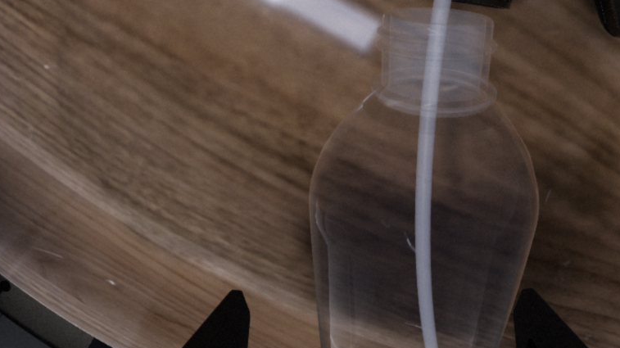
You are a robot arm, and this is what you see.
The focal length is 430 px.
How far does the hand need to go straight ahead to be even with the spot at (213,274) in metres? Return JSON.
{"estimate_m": 0.033}
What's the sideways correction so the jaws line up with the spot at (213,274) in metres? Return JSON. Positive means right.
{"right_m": -0.070}
